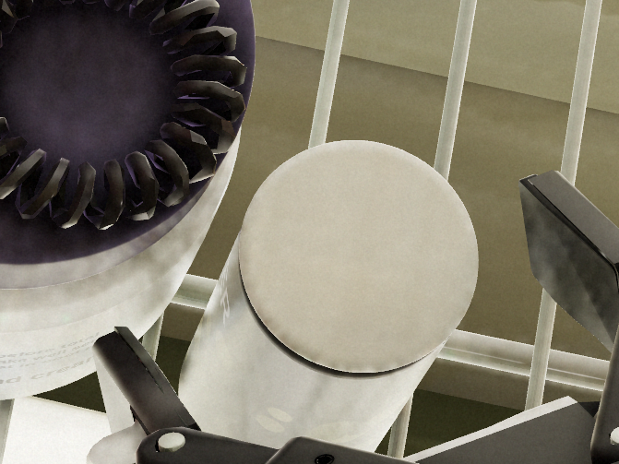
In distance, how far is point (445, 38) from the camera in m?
1.340

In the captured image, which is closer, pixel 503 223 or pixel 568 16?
pixel 568 16

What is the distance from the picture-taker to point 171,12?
2.099 feet

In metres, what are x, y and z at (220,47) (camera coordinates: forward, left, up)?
(0.645, 0.015, 0.032)

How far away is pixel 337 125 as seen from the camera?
4.827 feet

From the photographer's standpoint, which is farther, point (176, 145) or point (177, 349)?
point (177, 349)

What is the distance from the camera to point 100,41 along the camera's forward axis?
64.9 cm

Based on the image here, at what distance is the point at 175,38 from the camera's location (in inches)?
25.22

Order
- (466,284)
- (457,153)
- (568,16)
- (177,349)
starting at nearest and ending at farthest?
(466,284), (568,16), (457,153), (177,349)

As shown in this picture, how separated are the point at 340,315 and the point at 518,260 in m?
0.968

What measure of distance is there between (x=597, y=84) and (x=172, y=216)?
0.731 meters

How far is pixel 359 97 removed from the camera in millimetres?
1435

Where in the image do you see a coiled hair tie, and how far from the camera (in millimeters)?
(200, 33), 638 millimeters

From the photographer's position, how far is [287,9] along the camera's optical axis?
134.1 cm

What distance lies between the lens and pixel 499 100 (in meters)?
1.412

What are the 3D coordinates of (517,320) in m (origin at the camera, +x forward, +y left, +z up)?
(1.682, -0.093, -0.040)

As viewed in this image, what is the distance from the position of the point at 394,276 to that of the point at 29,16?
0.255ft

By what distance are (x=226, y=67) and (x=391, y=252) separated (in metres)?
0.042
